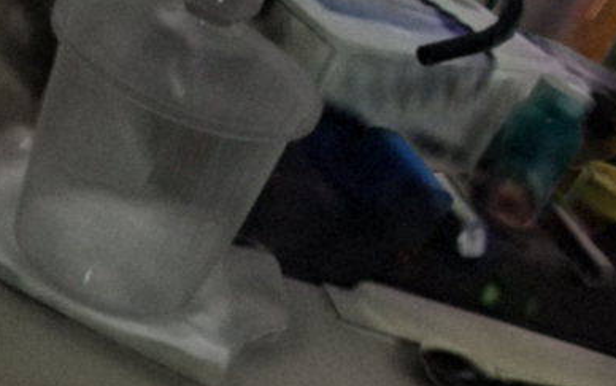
Under 1000 millimetres from the camera, the teal container at [537, 143]? (yes/no)
Answer:
Yes.
How do the clear lidded container at [218, 77] and point [254, 245] compare, which is closer to the camera?
Answer:
The clear lidded container at [218, 77] is in front.
Please tell me the depth of the slim rod at [578, 247] as seen from the camera.
Answer:
The slim rod at [578, 247] sits about 493 millimetres away.
What's the distance to the tissue at [245, 291] from the camera position?
Answer:
394 millimetres.
Find the distance between the teal container at [537, 143] and the tissue at [245, 291].
Answer:
It comes to 164 millimetres.
Point [485, 347] is how far from the camera?
Answer:
Estimated at 460 millimetres.
How far away does point [348, 142] sit from the point where this was shot?
Answer:
470 millimetres from the camera.
How far back from the lens is point [319, 135]?
Answer:
It's roughly 456 millimetres from the lens.
